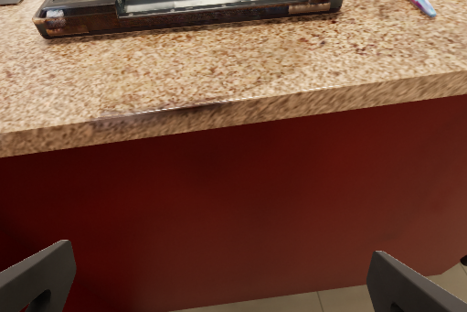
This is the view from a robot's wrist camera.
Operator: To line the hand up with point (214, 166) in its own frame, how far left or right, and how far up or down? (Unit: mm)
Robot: Left: 15 millimetres and down: 115 millimetres.
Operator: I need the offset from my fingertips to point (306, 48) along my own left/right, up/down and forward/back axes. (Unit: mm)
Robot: Right: 80 millimetres, up: 38 millimetres and forward: 240 millimetres.
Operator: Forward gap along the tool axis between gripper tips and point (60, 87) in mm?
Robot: 206 millimetres.
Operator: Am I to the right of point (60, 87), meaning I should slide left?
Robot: Yes.
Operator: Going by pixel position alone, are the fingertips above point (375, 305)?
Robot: Yes.
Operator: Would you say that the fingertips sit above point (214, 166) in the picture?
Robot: No.
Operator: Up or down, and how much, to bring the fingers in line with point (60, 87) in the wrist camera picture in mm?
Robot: Up: 4 millimetres.
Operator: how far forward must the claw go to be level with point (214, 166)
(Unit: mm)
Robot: 270 millimetres.
